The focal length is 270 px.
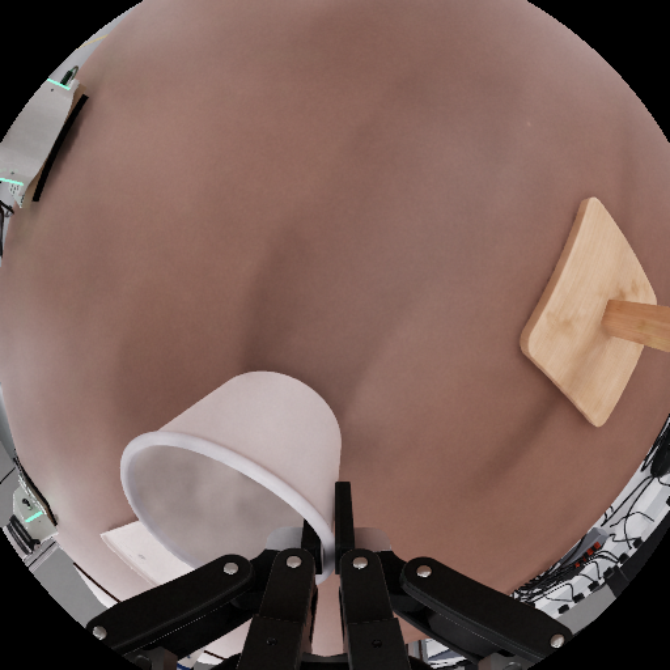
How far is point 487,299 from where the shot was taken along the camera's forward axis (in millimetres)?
165

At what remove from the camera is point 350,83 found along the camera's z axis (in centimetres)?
14.3

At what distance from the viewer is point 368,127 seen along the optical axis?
0.150 metres

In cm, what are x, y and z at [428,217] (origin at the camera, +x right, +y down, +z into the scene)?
(6.3, -7.9, 15.9)

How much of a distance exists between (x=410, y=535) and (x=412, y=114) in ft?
1.224

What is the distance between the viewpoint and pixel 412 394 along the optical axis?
0.594 feet

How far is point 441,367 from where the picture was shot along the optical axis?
176 mm

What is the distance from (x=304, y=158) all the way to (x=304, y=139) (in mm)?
18

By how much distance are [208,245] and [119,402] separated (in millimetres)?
195

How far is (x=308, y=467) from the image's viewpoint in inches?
3.41

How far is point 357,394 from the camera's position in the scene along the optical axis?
0.184 meters

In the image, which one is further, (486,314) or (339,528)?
(486,314)

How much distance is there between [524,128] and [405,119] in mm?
110

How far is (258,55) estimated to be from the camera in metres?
0.140

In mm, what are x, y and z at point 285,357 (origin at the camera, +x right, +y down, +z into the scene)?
(-34, 16, 184)

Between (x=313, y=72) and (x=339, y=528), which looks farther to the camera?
(x=313, y=72)

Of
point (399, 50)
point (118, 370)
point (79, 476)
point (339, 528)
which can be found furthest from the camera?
point (79, 476)

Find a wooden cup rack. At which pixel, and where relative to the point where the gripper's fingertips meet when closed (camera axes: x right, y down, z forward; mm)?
[567,340], offset (182, -69, 47)
